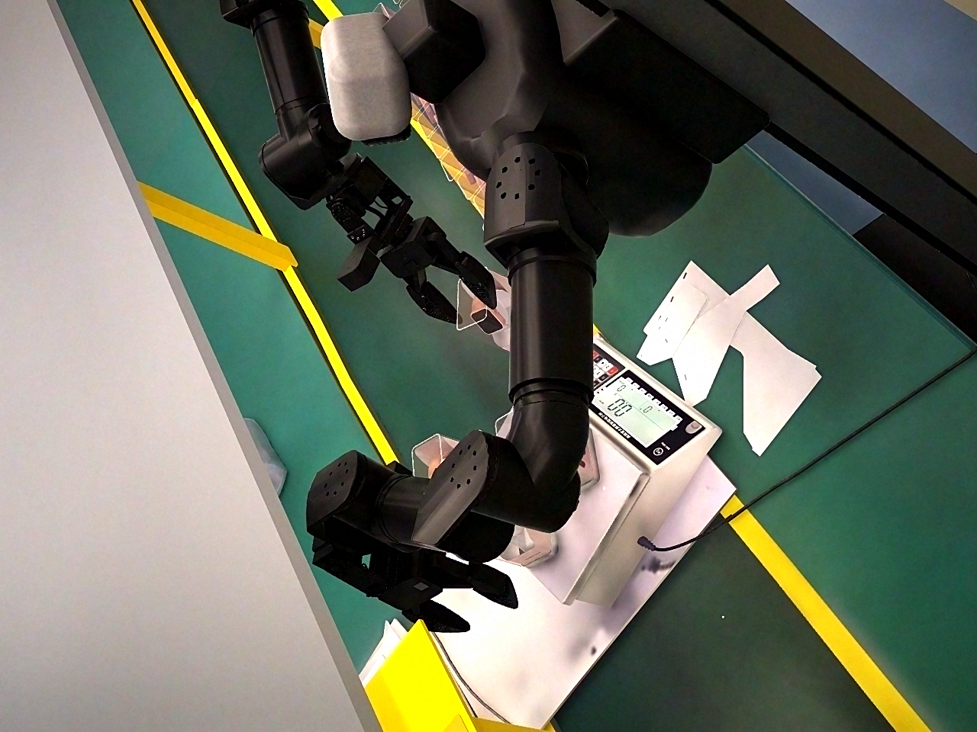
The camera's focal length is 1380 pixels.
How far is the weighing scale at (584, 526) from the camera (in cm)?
198.5
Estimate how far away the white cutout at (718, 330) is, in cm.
196.7
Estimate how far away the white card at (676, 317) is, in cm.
205.5
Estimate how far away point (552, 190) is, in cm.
139.9
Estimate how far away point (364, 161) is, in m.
1.900
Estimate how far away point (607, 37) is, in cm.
147.6
